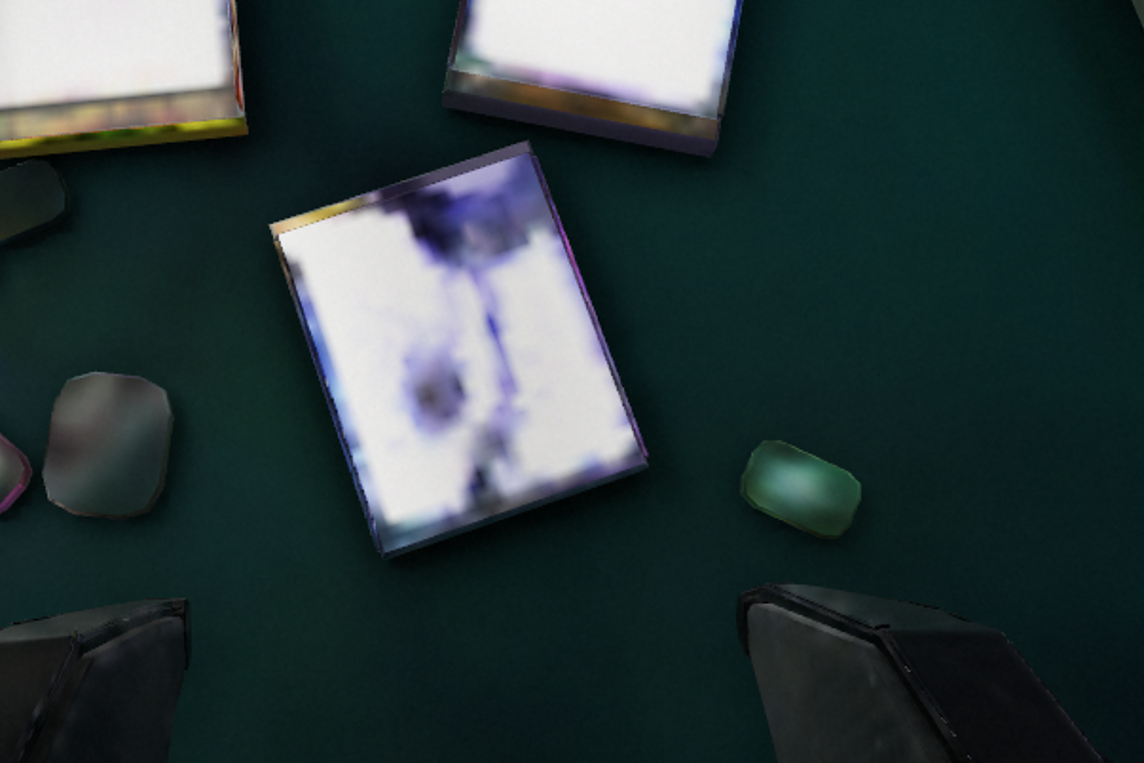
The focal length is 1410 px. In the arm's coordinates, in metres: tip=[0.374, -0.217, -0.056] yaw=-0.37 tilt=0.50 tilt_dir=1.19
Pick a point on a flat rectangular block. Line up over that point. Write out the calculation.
Flat rectangular block: pixel (429, 353)
Spot straight below the gripper: (457, 620)
Gap right in the image ≈ -0.003 m
Gap up in the image ≈ 0.025 m
Image right, in the arm's axes = (cos(yaw), sin(yaw)) = (cos(-0.37), sin(-0.37)) = (0.932, -0.362)
Image up, in the arm's axes = (-sin(yaw), cos(yaw)) = (0.362, 0.932)
Move = gap right × image right + gap up × image up = -0.003 × (0.932, -0.362) + 0.025 × (0.362, 0.932) = (0.006, 0.024) m
Target = tip + move = (0.374, -0.217) + (0.006, 0.024) = (0.380, -0.193) m
Length of the move = √(0.006² + 0.024²) = 0.025 m
Lined up to begin with (within 0.02 m)? 0.025 ≥ 0.02, so no
